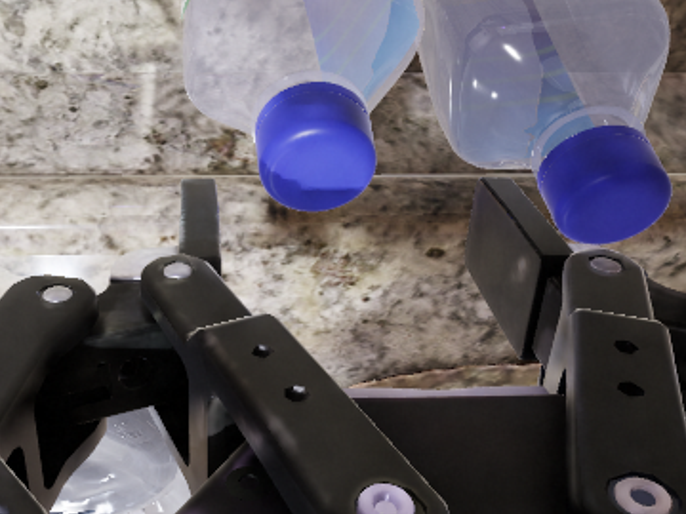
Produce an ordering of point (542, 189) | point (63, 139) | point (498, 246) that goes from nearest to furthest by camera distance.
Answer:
point (498, 246)
point (542, 189)
point (63, 139)

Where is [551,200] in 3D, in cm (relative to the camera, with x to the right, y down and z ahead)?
(5.6, -1.6, 22.5)

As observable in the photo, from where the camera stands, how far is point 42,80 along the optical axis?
0.364m

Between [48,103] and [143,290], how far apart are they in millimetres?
271

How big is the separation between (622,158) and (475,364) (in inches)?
7.78

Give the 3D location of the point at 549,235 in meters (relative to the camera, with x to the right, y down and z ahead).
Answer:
(0.036, -0.004, 0.147)

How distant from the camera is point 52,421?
0.117 meters

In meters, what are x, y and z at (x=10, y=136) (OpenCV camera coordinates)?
(-0.149, -0.054, 0.336)

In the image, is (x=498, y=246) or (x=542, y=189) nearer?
(x=498, y=246)

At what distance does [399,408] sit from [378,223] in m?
0.220

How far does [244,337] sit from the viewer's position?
98 mm

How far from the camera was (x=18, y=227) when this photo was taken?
293mm

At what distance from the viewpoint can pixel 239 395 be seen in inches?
3.54

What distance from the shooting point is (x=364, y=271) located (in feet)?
1.087

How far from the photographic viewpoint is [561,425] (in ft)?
0.331

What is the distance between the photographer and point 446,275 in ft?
1.114

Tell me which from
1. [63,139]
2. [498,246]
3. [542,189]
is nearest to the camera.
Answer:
[498,246]

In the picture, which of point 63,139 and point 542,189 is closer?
point 542,189

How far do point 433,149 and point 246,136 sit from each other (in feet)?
0.277

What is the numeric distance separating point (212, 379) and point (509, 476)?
0.036 metres

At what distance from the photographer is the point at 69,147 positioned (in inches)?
13.20

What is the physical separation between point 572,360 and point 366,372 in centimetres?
29.0
